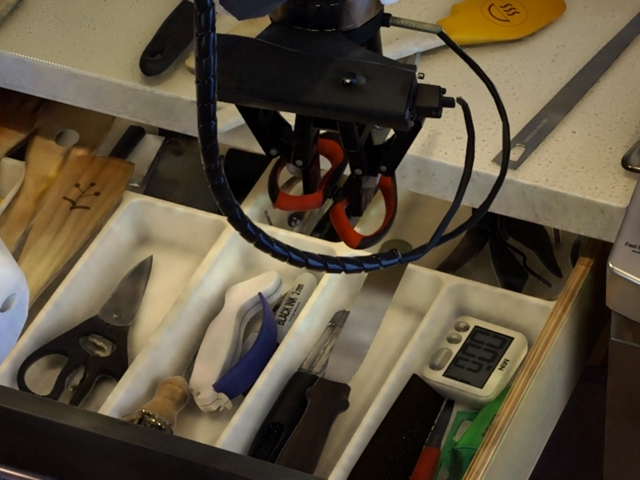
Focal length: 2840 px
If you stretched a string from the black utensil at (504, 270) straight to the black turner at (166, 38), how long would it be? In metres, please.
approx. 0.33 m

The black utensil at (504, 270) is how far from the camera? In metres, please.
approx. 2.25 m

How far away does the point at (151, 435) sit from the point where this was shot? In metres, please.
approx. 2.02 m

